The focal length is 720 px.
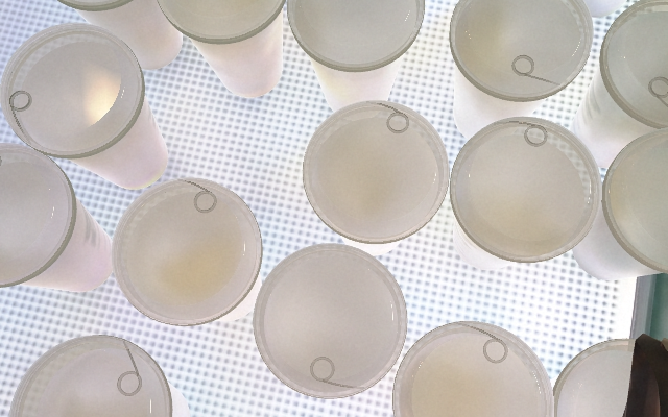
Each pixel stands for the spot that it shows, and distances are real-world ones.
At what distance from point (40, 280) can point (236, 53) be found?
0.206m

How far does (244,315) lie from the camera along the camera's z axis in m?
0.571

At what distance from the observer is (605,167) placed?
1.946 feet

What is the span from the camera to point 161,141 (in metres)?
0.575

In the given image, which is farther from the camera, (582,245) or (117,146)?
(582,245)

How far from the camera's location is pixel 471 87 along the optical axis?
0.494 meters

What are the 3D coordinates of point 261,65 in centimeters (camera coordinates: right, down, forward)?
(-5.6, -11.1, 55.8)

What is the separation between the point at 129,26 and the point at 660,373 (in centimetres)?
51.2

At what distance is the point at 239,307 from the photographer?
0.495 m

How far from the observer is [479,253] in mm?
499

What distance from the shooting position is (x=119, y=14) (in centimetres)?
51.6

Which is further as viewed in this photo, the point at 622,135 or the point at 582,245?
the point at 582,245

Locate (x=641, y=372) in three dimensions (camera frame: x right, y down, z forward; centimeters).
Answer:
(4.1, 2.2, 9.6)

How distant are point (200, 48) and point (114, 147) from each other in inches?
3.88

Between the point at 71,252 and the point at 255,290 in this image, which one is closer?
the point at 71,252

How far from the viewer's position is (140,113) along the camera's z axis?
49.2 centimetres

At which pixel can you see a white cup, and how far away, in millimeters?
(182, 247), 433 millimeters

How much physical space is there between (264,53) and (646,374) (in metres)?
0.477
